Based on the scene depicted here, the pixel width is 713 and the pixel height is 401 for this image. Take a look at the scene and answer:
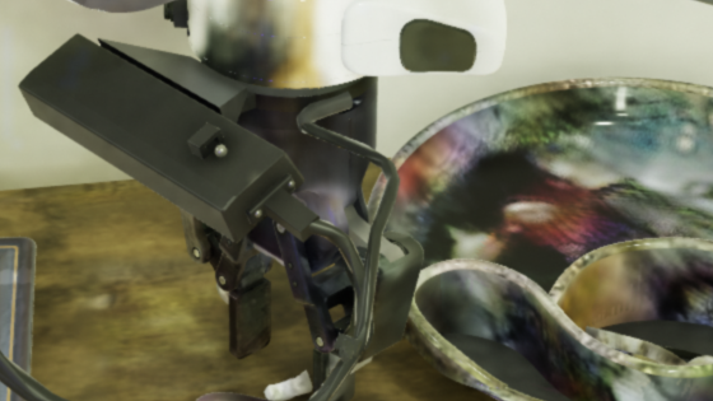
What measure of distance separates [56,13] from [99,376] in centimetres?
20.3

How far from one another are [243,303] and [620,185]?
243mm

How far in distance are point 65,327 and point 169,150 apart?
23.6 cm

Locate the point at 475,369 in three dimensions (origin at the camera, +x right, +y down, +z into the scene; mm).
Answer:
(53, 75, 871)

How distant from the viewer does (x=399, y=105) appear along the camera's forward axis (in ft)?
3.574

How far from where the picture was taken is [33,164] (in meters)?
1.069

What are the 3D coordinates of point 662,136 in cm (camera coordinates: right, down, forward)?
(16.6, -3.4, 106.8)

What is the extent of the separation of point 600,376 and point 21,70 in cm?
35.7

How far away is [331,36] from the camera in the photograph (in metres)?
0.780

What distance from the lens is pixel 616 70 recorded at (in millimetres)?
1102

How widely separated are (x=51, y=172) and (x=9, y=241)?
0.098 m

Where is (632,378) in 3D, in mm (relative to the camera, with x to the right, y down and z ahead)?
(122, 79, 870)

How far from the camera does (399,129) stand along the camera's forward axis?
1.098 metres

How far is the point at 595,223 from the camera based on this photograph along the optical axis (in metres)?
1.029

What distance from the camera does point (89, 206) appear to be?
1.057 meters

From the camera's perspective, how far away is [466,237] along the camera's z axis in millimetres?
1010

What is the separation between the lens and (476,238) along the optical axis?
101.0cm

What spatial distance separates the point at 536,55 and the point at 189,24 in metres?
0.322
